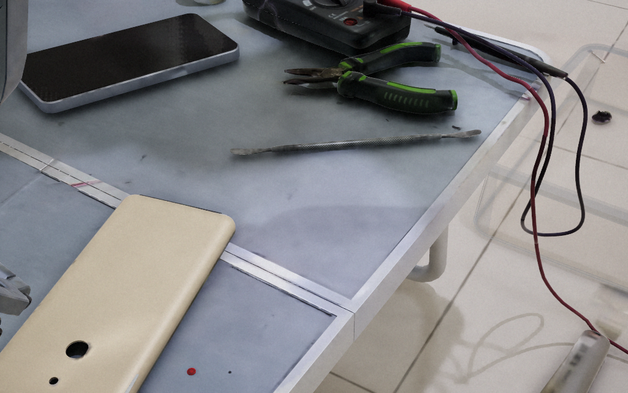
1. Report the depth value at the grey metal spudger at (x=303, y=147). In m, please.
I'd estimate 0.521 m.
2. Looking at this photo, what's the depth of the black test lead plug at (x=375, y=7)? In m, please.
Maybe 0.591 m.
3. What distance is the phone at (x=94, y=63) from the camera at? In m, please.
It's roughly 0.589 m from the lens.
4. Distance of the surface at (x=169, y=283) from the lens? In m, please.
Somewhere near 0.424 m.
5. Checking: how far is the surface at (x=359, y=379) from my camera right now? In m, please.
About 0.709 m from the camera.
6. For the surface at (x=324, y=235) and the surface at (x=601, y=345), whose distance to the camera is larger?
The surface at (x=601, y=345) lies farther out.
